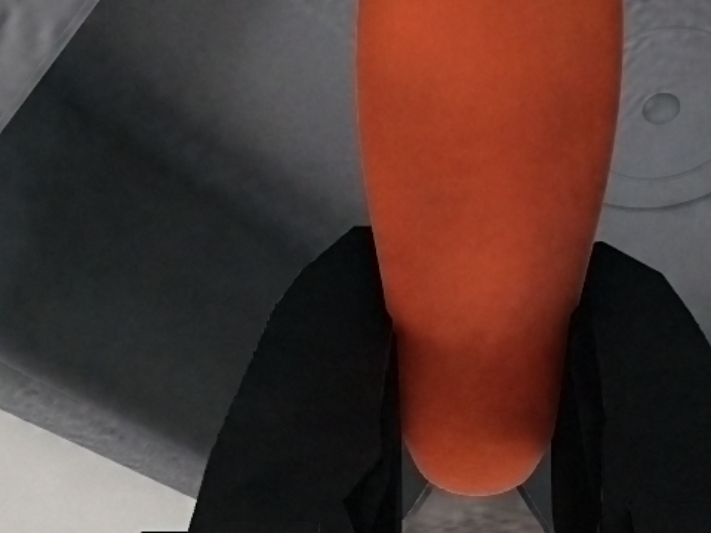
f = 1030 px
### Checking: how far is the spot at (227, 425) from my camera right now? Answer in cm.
9.3 cm

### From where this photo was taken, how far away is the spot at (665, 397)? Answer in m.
0.090 m

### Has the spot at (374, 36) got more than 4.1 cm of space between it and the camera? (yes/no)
yes

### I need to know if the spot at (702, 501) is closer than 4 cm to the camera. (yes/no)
no

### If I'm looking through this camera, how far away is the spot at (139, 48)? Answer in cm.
21.2 cm

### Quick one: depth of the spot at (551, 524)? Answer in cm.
24.5 cm

